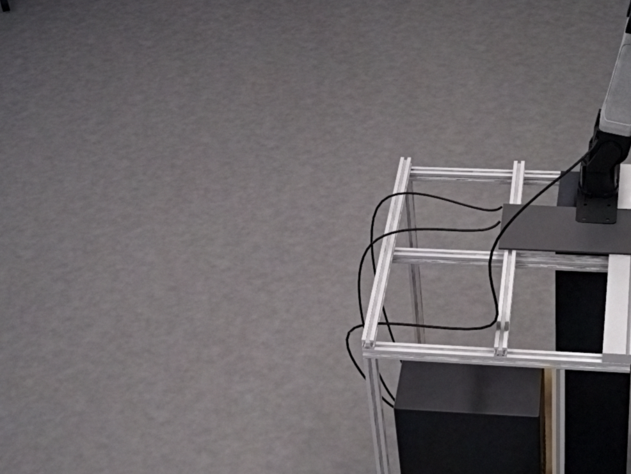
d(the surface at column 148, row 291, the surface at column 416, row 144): 0.9 meters
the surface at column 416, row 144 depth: 3.8 meters
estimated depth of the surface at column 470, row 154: 3.7 meters
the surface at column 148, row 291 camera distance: 3.4 meters
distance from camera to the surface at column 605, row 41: 4.1 meters
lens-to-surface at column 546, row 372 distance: 2.8 meters
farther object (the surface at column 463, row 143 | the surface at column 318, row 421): the surface at column 463, row 143
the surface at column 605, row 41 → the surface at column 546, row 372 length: 1.6 meters
